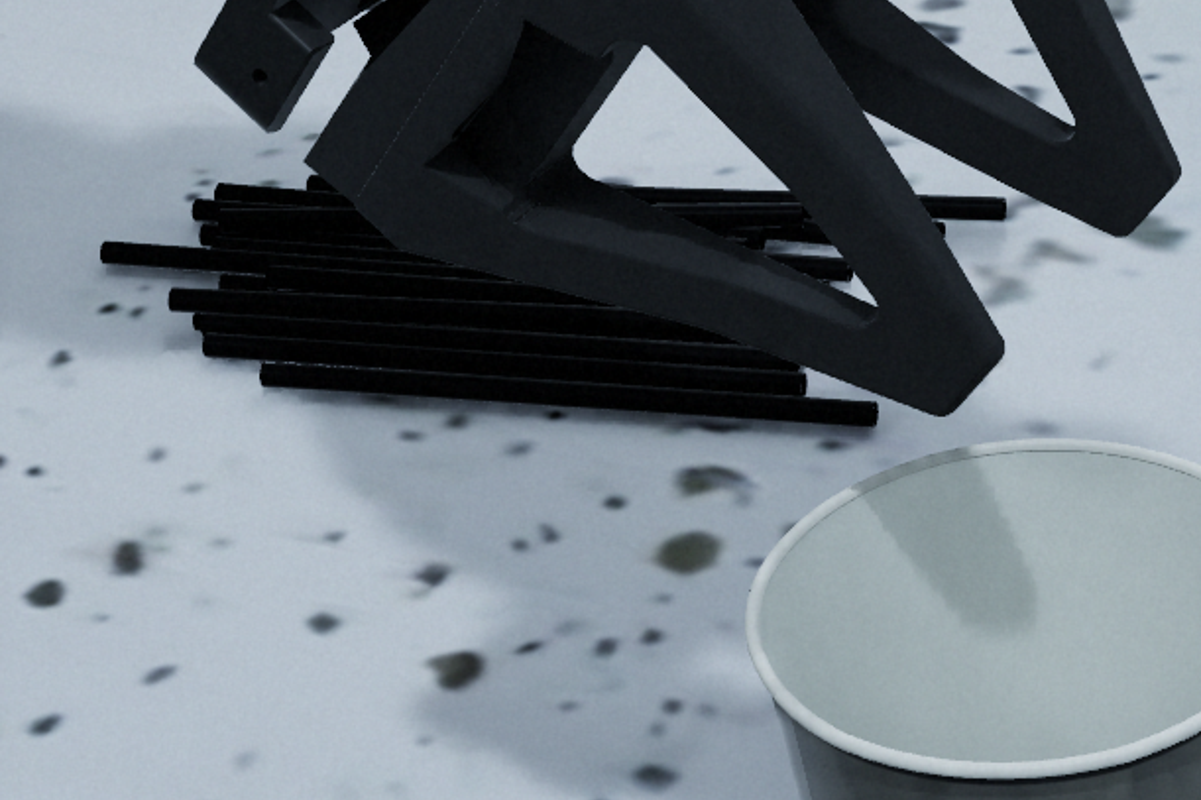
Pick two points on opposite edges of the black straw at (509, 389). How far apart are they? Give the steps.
Actual span ≈ 12.0 cm
Endpoints: (259, 373), (878, 414)
Apparent span = √((878 - 259)² + (414 - 373)²) = 620 px
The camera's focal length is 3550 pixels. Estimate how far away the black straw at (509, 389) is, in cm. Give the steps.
Depth = focal length · actual span / apparent span = 3550 · 12.0 / 620 = 68.7 cm
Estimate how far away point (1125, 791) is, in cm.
41.9
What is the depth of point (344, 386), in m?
0.67
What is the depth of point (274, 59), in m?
0.45
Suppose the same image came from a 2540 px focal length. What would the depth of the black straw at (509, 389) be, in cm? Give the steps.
Depth = focal length · actual span / apparent span = 2540 · 12.0 / 620 = 49.2 cm
